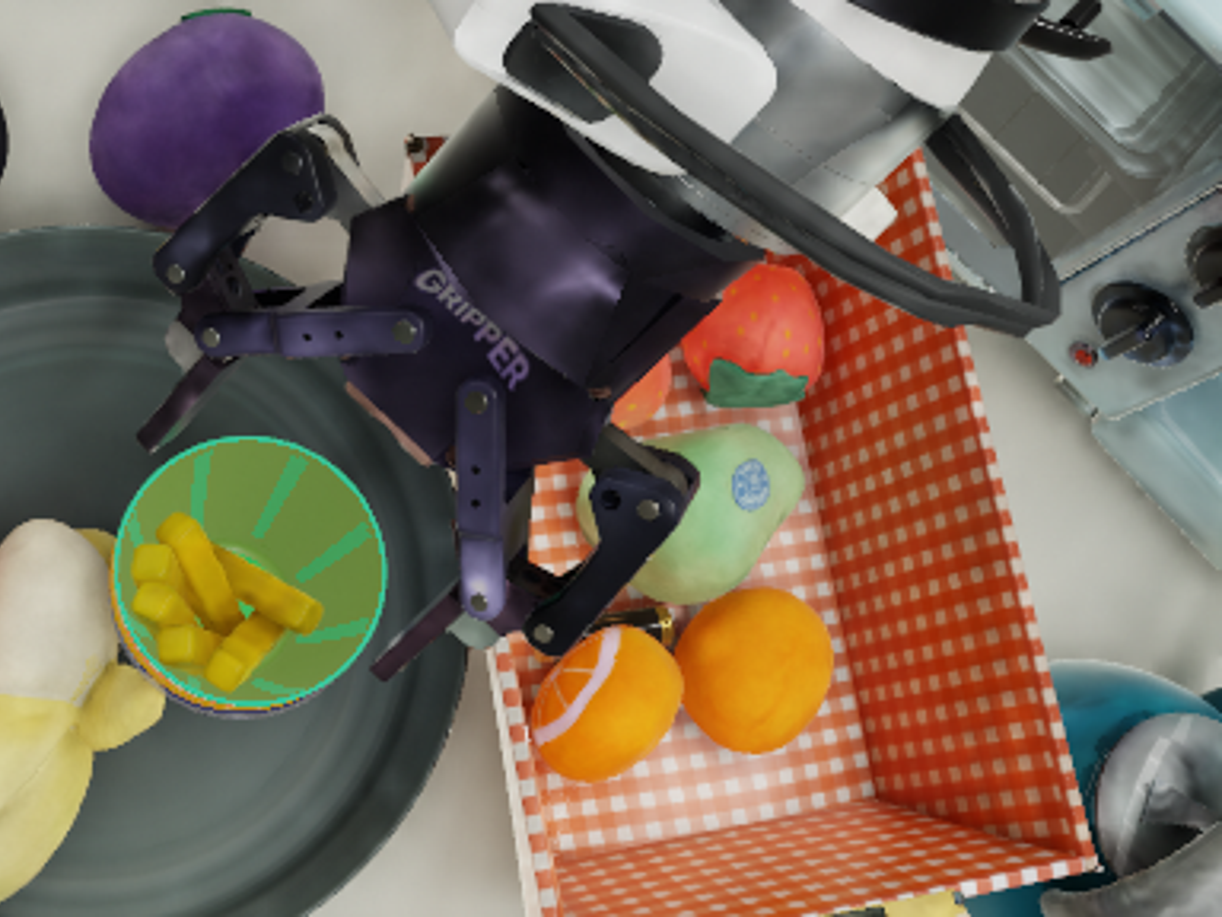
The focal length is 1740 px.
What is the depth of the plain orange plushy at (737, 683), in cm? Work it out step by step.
Physical span ≈ 5.7 cm
Opposite edges: (697, 724), (813, 608)
Apparent span = √((813 − 697)² + (724 − 608)²) = 164 px
Depth = focal length × physical span ÷ apparent span = 1740 × 5.7 ÷ 164 = 60.5 cm
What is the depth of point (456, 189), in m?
0.408
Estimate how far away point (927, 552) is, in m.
0.597
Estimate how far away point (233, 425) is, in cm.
62.1
